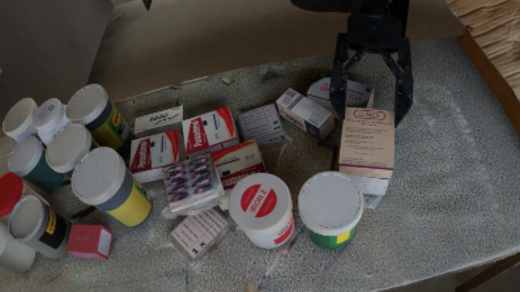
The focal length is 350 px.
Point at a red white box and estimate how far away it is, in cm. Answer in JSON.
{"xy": [197, 132], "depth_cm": 58.4}
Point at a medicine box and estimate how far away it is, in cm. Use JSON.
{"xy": [371, 149], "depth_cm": 46.0}
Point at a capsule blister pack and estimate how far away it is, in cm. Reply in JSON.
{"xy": [200, 172], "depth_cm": 53.1}
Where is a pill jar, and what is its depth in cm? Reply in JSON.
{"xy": [33, 233], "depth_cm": 46.9}
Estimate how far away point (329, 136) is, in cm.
58.3
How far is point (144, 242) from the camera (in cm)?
53.8
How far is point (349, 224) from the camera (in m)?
0.398
